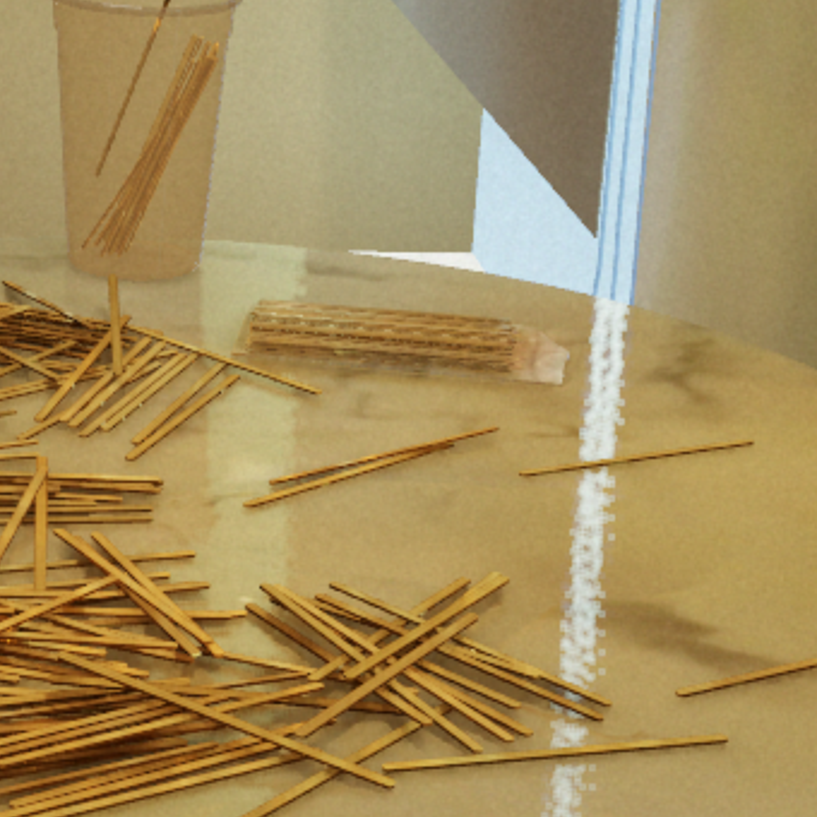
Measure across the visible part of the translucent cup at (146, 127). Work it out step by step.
Actual span ≈ 8.8 cm
Edge pixels: (60, 127), (218, 127)
Span in the image = 218 - 60 = 158 px
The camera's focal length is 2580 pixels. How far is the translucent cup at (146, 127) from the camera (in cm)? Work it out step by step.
Depth = focal length * actual span / span in the image = 2580 * 8.8 / 158 = 143.7 cm
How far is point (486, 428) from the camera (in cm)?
124.1
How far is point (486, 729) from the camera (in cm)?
94.3
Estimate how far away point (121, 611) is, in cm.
101.5
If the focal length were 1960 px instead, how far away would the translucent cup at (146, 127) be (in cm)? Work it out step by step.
Depth = focal length * actual span / span in the image = 1960 * 8.8 / 158 = 109.2 cm
